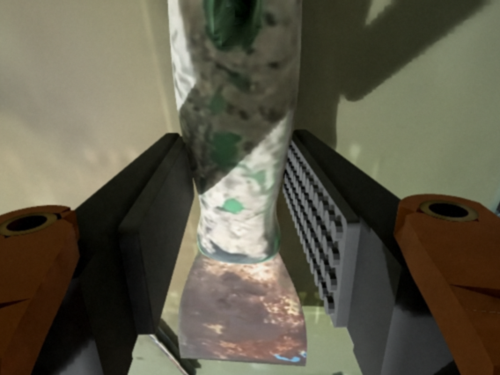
Horizontally, the thin metal strip near (185,367) is offset from the gripper to the left.
In the wrist view, the vertical jog that puts the tool tip in line with the thin metal strip near (185,367) is 17.8 cm down.
